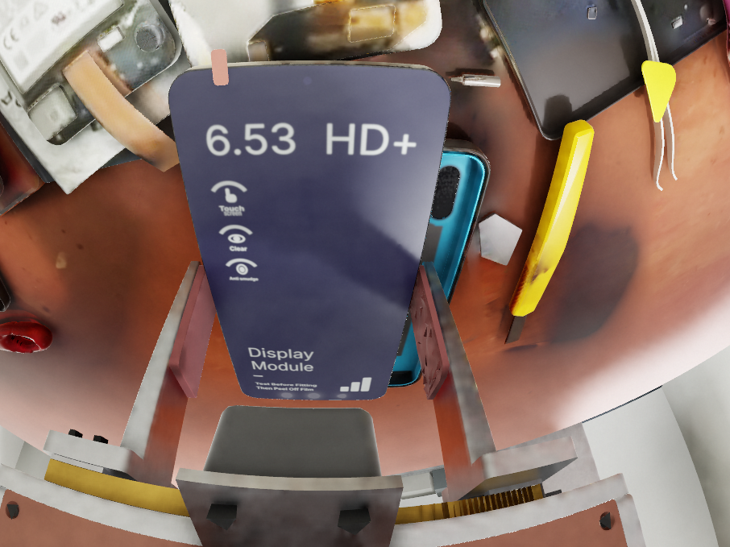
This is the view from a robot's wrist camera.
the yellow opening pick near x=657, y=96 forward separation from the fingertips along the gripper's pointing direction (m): 0.025
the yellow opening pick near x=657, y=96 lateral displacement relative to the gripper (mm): right by 145
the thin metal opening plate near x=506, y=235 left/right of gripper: right
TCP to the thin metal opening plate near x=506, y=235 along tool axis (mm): 34
